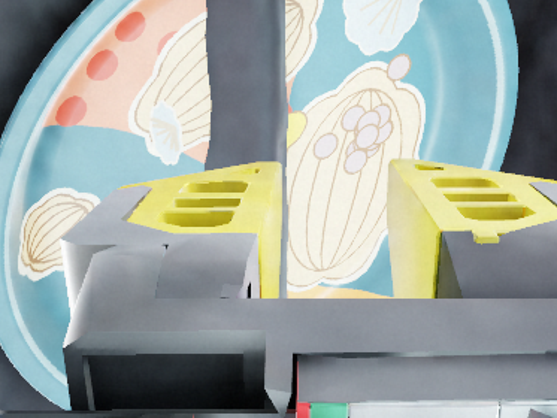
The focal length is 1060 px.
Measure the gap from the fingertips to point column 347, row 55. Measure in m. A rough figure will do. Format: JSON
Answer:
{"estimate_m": 0.13}
